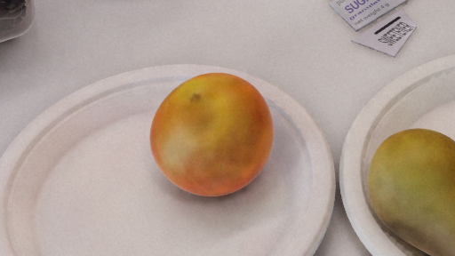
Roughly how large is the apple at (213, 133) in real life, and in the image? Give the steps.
Actual size ≈ 7.7 cm
Edge pixels: (168, 179), (257, 90)
Apparent size = √((257 - 168)² + (179 - 90)²) = 126 px
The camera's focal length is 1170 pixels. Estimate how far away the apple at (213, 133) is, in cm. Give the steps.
Depth = focal length × actual size / apparent size = 1170 × 7.7 / 126 = 71.5 cm
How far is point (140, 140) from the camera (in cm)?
79.8
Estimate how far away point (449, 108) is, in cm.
82.2
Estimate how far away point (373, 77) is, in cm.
84.8
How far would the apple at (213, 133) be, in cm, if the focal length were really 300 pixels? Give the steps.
Depth = focal length × actual size / apparent size = 300 × 7.7 / 126 = 18.3 cm
